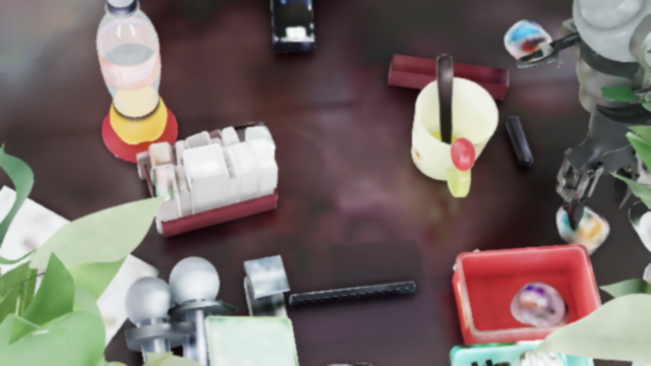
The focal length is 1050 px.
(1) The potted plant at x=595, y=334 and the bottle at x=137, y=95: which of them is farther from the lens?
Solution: bottle
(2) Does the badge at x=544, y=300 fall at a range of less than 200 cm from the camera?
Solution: yes
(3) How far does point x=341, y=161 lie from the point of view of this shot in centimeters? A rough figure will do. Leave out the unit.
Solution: 125
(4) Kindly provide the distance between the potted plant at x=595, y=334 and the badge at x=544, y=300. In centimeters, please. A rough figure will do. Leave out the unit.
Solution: 24
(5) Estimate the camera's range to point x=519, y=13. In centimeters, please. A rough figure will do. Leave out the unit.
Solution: 138
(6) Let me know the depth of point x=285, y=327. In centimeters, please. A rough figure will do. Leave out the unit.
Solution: 110
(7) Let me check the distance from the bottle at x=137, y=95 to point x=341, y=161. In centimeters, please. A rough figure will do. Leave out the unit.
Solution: 26
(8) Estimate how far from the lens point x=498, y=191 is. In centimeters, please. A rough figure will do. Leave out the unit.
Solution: 125
